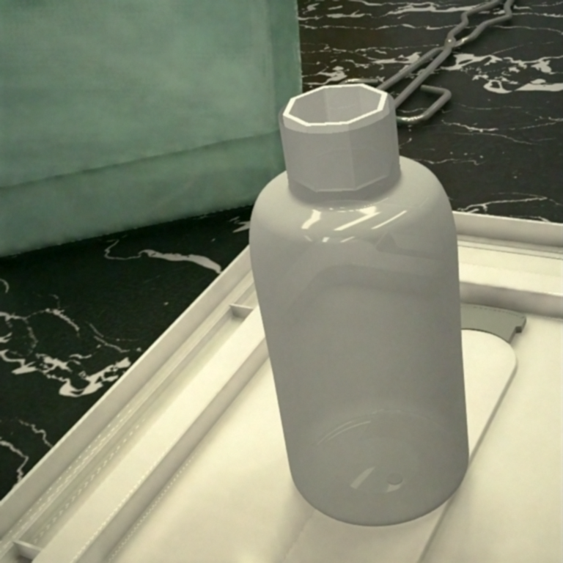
Looking at the white bottle seen at [379, 223] and the spot at [476, 289], the camera sits closer to the white bottle seen at [379, 223].
The distance between the lens and the spot at [48, 133] is 449 millimeters.
Between the spot at [145, 558] and the spot at [146, 235], the one that lies farther from the camera is the spot at [146, 235].
A straight line from the spot at [48, 133] to the white bottle seen at [379, 223] would be 241 millimeters long.
The camera sees the spot at [209, 474] at a depth of 338 millimeters.
In camera coordinates, the spot at [254, 364] has a depth of 379 millimeters.
